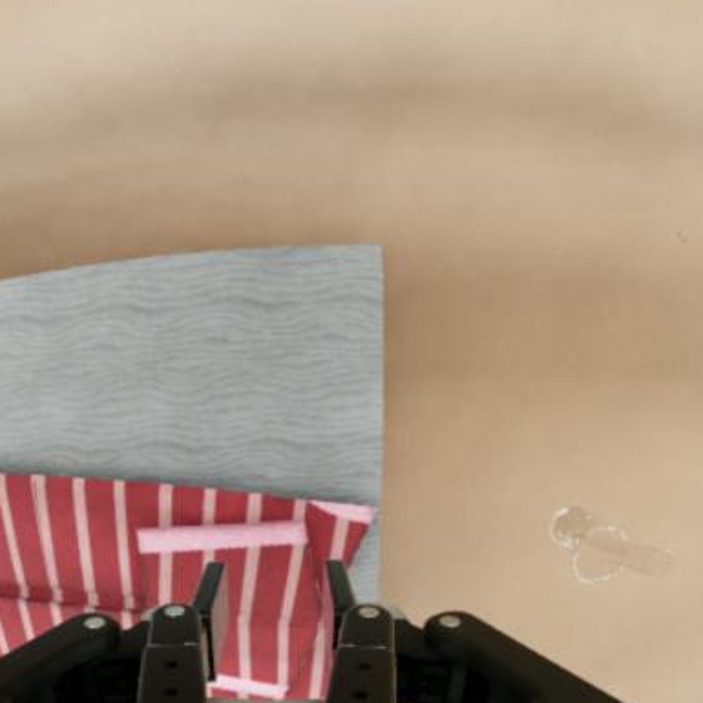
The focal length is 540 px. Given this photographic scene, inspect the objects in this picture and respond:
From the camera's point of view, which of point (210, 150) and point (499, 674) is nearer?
point (499, 674)

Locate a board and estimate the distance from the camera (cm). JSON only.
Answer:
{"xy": [97, 340], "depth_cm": 27.6}

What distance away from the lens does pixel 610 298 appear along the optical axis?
0.386 m

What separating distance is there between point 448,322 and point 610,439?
172 mm

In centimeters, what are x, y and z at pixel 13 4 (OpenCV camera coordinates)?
(-23.4, -28.4, 29.6)

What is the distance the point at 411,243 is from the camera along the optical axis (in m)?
0.363

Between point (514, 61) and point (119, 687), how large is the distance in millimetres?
425

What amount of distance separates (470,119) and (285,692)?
42.1 cm

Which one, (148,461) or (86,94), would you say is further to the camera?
(86,94)

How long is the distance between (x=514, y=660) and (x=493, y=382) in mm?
305

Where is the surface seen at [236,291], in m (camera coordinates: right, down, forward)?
(-0.060, -0.033, 0.282)

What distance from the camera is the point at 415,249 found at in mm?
364

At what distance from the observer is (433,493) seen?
39.4 cm

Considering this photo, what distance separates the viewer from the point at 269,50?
0.331m

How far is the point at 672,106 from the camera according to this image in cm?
36.8

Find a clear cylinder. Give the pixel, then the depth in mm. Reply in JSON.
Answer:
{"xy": [621, 554], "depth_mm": 305}

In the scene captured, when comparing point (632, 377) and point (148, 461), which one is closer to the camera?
point (148, 461)

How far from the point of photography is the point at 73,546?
282mm

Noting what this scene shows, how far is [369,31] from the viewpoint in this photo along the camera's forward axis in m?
0.336
